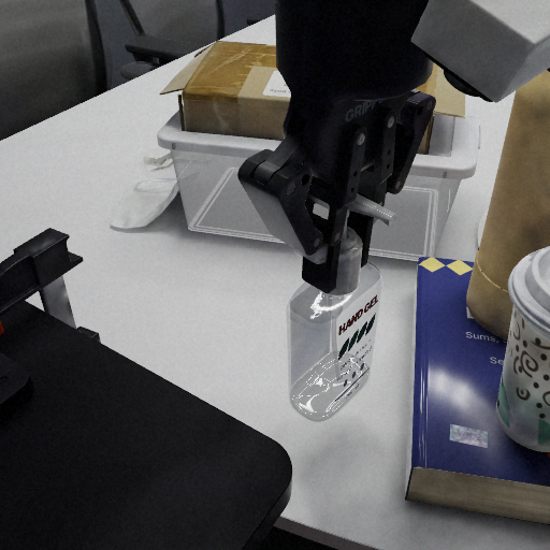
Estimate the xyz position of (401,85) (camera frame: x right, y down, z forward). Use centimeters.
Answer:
(5.5, -8.2, 25.7)

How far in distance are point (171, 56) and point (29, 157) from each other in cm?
71.2

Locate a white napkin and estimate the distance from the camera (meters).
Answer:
(144, 201), 0.759 meters

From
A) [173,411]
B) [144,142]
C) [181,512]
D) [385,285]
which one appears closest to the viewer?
[181,512]

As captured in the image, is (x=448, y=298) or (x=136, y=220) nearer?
(x=448, y=298)

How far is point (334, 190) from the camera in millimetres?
305

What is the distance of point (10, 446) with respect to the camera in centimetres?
30.0

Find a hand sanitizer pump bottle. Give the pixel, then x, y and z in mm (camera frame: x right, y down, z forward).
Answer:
[331,333], at (34, 35, 356)

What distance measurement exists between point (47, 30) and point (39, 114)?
20.3cm

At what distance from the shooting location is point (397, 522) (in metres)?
0.41

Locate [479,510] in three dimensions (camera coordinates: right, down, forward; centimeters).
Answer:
(14.2, 16.4, 41.4)

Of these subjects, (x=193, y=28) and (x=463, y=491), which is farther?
(x=193, y=28)

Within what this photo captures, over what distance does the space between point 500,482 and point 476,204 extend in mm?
432

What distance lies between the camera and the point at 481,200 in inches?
29.66

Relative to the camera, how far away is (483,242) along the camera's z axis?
476 mm

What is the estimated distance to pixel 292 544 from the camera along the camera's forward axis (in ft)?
3.80

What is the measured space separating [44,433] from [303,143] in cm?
19.7

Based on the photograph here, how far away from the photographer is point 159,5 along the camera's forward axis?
1745 mm

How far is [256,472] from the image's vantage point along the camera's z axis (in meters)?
0.29
